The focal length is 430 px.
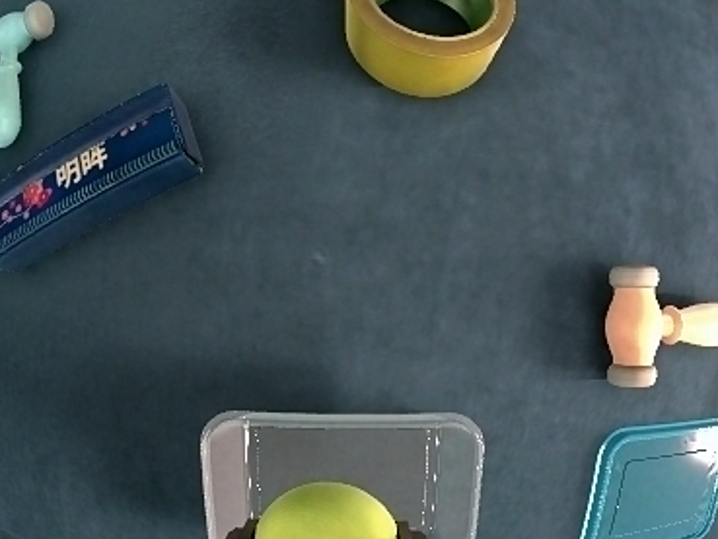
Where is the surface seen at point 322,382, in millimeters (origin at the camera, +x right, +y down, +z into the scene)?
(-21, 65, 245)

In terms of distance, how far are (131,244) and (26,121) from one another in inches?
6.04

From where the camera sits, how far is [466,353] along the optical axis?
0.25 metres

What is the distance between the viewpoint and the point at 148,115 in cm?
22.0

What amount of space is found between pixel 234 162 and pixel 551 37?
248 mm

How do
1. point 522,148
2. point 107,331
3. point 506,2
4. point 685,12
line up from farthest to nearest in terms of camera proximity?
point 685,12 → point 522,148 → point 107,331 → point 506,2

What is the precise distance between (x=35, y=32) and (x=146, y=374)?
285 mm

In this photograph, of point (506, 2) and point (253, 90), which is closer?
point (506, 2)

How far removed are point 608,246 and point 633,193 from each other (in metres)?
0.05

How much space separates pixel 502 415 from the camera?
24.6 cm

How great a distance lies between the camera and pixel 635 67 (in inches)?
10.88

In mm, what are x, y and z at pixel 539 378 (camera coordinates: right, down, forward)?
(114, 67, 249)

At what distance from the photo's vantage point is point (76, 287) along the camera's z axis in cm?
24.5

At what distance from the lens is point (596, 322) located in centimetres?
25.4

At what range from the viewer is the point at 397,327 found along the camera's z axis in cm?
25.0

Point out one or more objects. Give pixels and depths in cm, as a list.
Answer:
- yellow tape roll (430, 61): 22.2 cm
- light orange toy hammer (709, 327): 22.6 cm
- dark blue case (123, 176): 21.6 cm
- teal toy hammer (4, 113): 23.3 cm

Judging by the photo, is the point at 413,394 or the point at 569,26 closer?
the point at 413,394

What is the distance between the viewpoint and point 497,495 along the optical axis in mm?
241
